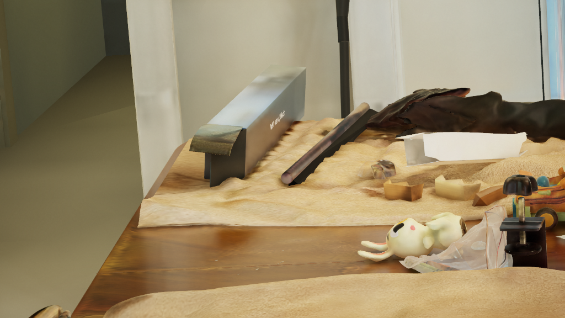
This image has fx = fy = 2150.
[request] What's the depth of the white paper package at pixel <448, 146> in this frame? Answer in a sentence.
[reply] The distance from the camera to the white paper package at pixel <448, 146> is 2.92m.
[request] Find the distance between the pale yellow toy at pixel <411, 234> and the camera. Answer in a sentence.
[reply] Along the camera's viewing axis, the pale yellow toy at pixel <411, 234> is 2.62m out.
[request] Between the long dark rod at pixel <339, 139> and the white paper package at pixel <448, 146>, what's the distance? Answer in a sentence.
[reply] The segment joining the long dark rod at pixel <339, 139> and the white paper package at pixel <448, 146> has a length of 0.32m.
[request] If I drew a straight line from the pale yellow toy at pixel <411, 234> to the long box at pixel <226, 158>, how long would it be? Answer in a sentence.
[reply] Measured point to point, the pale yellow toy at pixel <411, 234> and the long box at pixel <226, 158> are 0.48m apart.
[request] The long dark rod at pixel <339, 139> is less than 2m from camera, true? Reply YES or NO.
[reply] NO
[request] Any idea how far the point at <232, 273> is from the point at <395, 89>? Answer in a sentence.
[reply] The segment joining the point at <232, 273> and the point at <395, 89> has a length of 1.85m.
